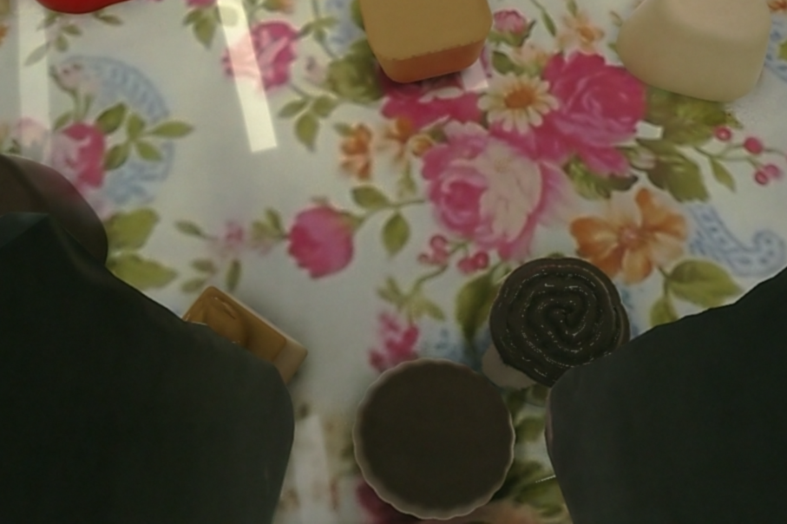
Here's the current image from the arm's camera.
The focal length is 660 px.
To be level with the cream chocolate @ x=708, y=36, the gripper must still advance 55 mm.
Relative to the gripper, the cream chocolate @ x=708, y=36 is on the right.
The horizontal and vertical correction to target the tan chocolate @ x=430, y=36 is 4 mm right and 45 mm up.
